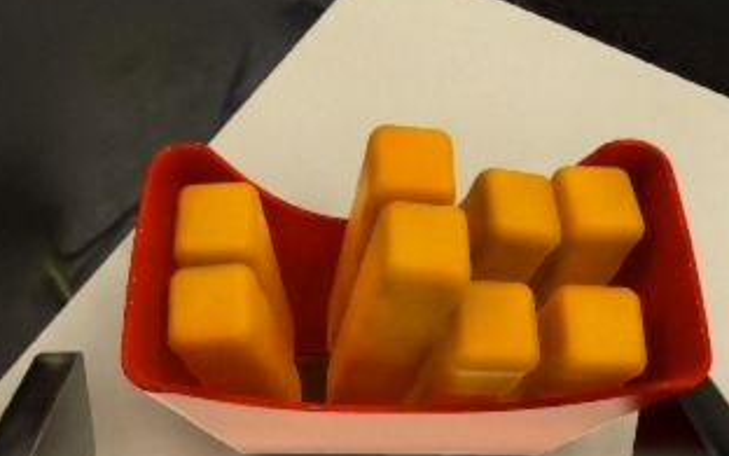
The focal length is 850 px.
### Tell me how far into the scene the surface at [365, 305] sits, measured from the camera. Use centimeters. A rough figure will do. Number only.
12

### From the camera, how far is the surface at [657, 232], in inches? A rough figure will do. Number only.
5

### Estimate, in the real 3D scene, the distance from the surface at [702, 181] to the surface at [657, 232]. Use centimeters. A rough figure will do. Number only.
9

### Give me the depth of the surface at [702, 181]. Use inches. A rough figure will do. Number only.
8

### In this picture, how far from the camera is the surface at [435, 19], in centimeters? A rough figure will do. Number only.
22

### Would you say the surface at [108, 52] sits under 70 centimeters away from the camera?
no

